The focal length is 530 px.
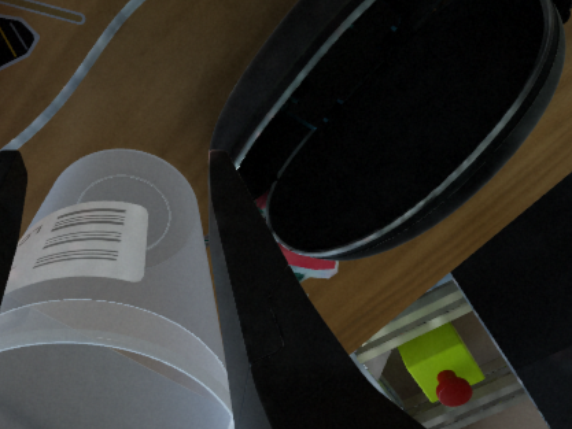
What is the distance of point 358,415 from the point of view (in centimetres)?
7.5

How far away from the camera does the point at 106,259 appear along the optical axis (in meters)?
0.189

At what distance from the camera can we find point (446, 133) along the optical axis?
0.256m

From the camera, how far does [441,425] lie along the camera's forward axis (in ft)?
2.599

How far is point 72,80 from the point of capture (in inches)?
6.50

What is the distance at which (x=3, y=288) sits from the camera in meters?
0.110

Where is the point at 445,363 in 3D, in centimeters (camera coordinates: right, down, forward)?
(16.7, 15.3, 69.3)

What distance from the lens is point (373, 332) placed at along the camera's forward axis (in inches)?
14.92

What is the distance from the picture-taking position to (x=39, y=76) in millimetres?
238

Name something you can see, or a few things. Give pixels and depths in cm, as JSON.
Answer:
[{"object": "black glasses case", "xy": [442, 104], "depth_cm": 26.0}]
